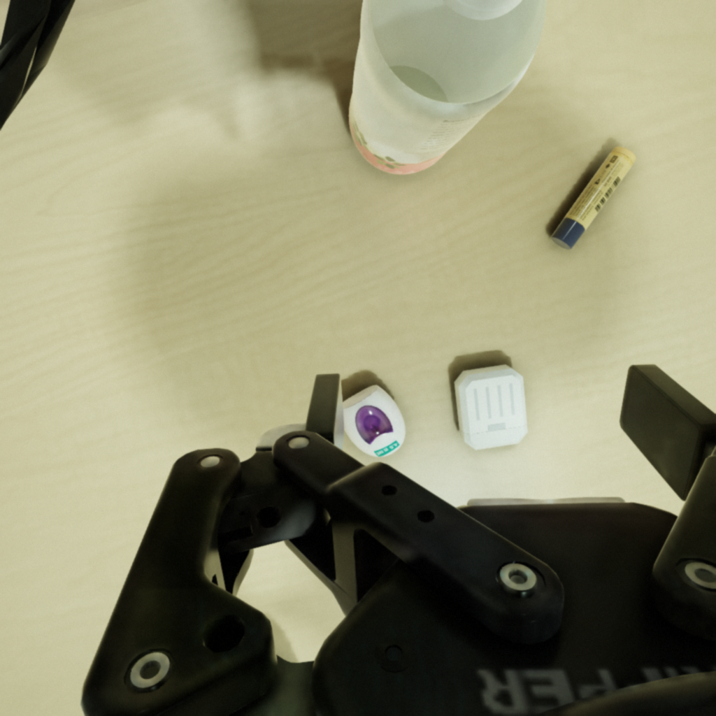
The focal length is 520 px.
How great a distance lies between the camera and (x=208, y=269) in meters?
0.342

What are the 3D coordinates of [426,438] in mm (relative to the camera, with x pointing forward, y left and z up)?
(371, -49, -58)

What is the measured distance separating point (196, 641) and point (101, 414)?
326 millimetres

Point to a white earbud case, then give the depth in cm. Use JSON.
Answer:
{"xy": [480, 395], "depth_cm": 34.4}

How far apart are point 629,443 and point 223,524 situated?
1.157 feet

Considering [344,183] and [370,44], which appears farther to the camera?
[344,183]

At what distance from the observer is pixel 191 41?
0.316 meters

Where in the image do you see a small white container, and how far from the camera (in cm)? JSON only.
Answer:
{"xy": [362, 412], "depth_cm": 34.2}

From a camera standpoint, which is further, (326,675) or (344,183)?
(344,183)

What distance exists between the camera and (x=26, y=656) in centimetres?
38.9

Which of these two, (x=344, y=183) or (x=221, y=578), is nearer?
(x=221, y=578)

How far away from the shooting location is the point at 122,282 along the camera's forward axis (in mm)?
341

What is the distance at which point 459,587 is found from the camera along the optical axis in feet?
0.243

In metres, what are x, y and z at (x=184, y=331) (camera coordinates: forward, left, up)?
(0.349, 0.117, 0.018)

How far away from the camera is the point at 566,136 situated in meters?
0.336

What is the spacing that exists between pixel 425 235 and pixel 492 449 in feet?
0.526

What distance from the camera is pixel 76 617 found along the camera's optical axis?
0.385 metres

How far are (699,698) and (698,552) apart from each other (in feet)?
0.145

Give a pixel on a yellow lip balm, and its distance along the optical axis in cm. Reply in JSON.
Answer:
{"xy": [614, 177], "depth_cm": 32.7}

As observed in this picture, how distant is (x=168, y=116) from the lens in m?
0.323
